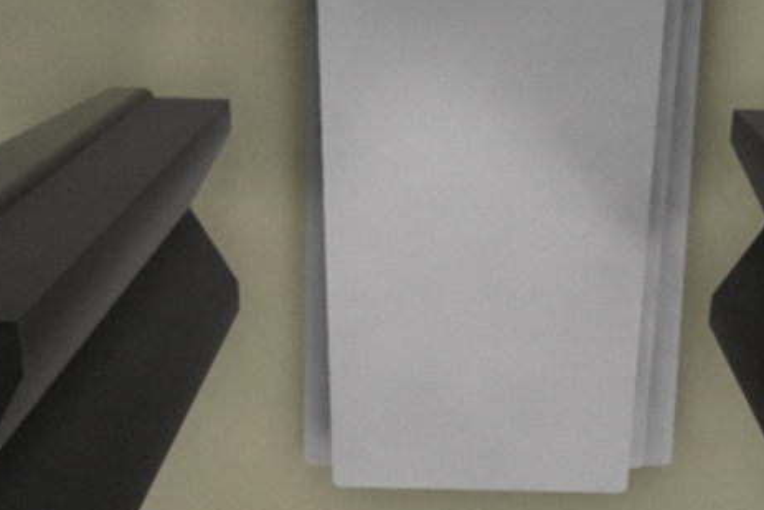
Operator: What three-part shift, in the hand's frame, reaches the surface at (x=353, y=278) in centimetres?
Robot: 1.3 cm left, 1.0 cm down, 0.6 cm forward
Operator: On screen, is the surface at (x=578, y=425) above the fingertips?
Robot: No
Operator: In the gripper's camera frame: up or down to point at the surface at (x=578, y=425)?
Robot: Down
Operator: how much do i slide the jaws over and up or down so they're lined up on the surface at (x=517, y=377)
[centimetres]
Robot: 0.5 cm right, 2.2 cm down
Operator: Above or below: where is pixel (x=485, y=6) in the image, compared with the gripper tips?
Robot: Above
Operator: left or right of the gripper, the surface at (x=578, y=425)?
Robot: Right
